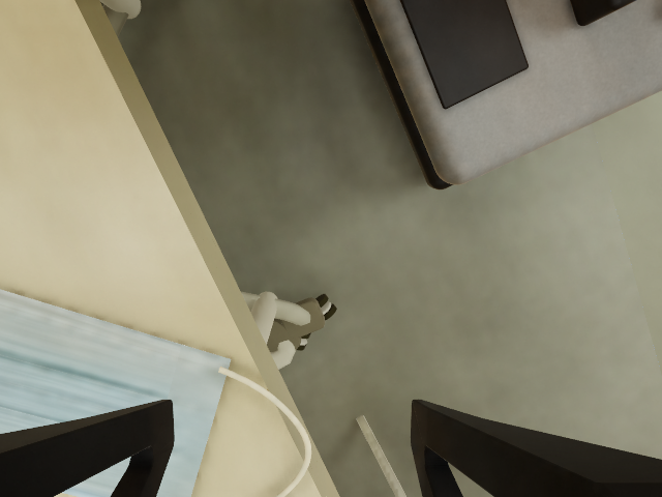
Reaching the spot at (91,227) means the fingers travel 0.08 metres to the left, 0.05 metres up and 0.05 metres forward.
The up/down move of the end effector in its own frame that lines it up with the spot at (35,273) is 0.03 metres up.
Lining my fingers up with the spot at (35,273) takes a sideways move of 0.11 metres to the left.
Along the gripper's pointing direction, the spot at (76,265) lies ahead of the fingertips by 0.05 metres.
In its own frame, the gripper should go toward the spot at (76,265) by 0.09 metres to the left and 0.04 metres up.
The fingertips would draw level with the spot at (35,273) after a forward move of 0.05 metres.
